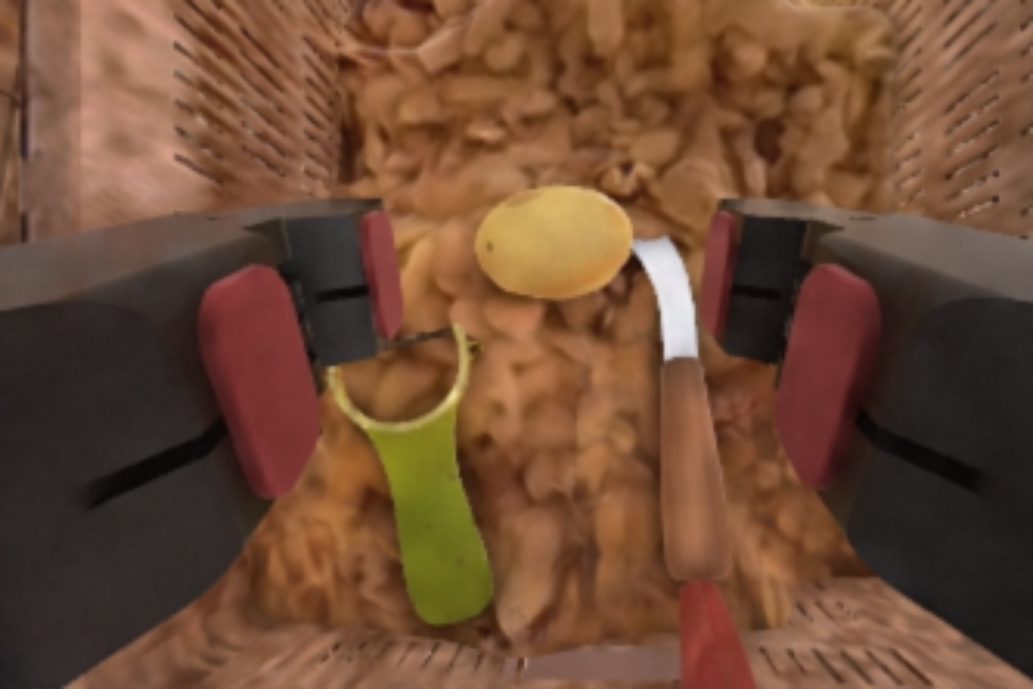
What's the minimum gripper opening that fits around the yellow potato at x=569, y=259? 45 mm.
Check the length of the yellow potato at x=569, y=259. 67 mm.
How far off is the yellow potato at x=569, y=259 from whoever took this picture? 199 mm.
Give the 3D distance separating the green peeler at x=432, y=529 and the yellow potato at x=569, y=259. 122 mm.
